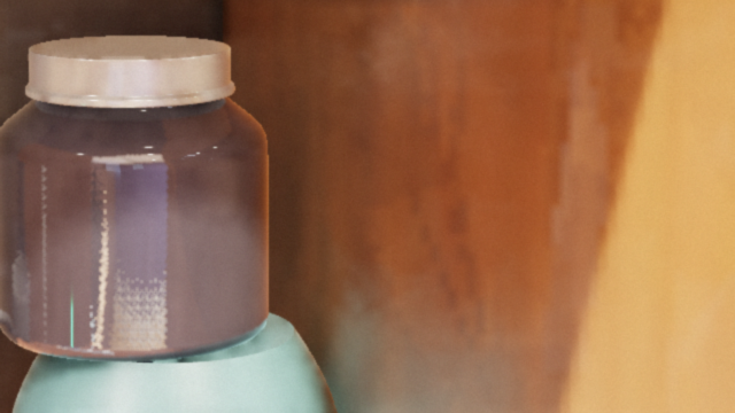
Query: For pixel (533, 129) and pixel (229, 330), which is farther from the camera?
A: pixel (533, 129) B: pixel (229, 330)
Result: B: pixel (229, 330)
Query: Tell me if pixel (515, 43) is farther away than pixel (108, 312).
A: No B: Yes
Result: A: No
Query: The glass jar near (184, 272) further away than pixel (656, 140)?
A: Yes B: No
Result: A: Yes
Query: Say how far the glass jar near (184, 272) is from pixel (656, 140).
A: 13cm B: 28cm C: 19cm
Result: C: 19cm
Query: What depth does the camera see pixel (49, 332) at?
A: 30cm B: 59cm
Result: B: 59cm
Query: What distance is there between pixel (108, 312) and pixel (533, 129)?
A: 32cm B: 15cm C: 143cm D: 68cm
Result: B: 15cm
